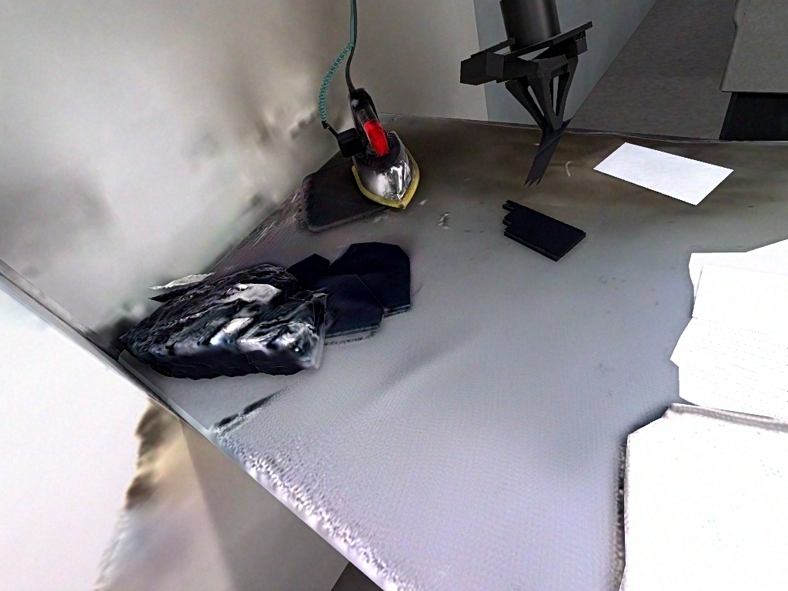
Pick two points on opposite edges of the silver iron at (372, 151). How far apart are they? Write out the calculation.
Real size ≈ 9.6 cm
Endpoints: (354, 164), (397, 135)
Size in pixels = √((397 − 354)² + (164 − 135)²) = 52 px
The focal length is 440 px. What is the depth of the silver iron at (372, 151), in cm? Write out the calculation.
Distance from the camera = focal length × real size / size in pixels = 440 × 9.6 / 52 = 81.2 cm
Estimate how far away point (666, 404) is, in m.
0.440
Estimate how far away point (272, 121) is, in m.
0.893
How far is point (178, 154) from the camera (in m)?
0.767
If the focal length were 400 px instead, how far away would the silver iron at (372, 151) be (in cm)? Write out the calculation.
Distance from the camera = focal length × real size / size in pixels = 400 × 9.6 / 52 = 73.8 cm
